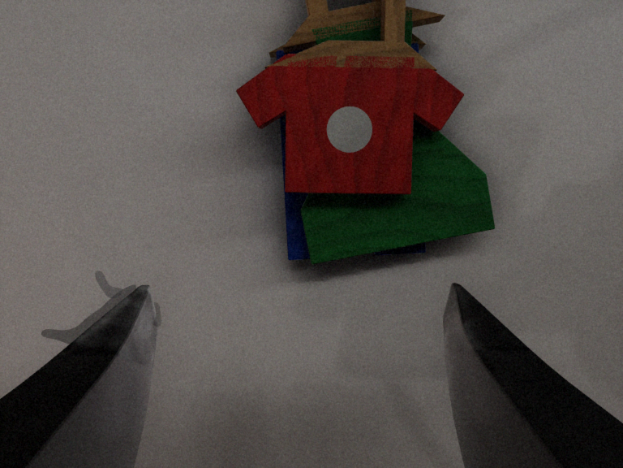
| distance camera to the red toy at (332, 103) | 0.14 m |
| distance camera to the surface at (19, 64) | 0.16 m |
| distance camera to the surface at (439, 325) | 0.16 m |
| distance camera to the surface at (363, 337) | 0.16 m |
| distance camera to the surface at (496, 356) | 0.09 m |
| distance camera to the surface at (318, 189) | 0.14 m |
